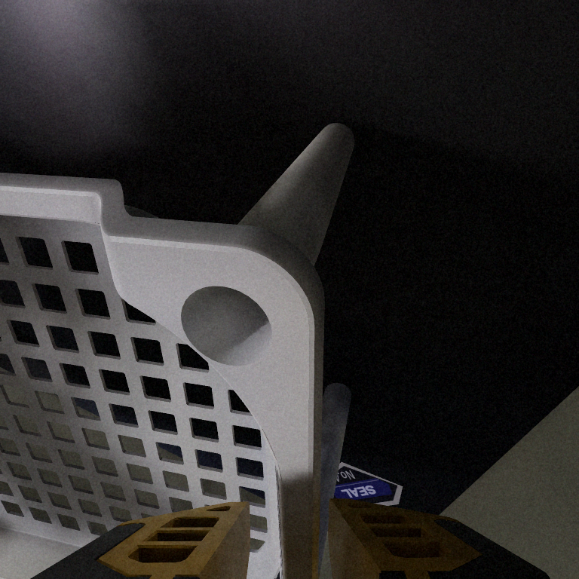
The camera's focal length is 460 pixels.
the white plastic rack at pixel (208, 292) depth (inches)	3.3
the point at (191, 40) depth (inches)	8.3
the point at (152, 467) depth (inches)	6.3
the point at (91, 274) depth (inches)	4.8
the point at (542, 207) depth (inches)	8.2
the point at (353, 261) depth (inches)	9.6
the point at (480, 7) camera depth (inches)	7.0
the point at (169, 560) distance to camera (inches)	3.4
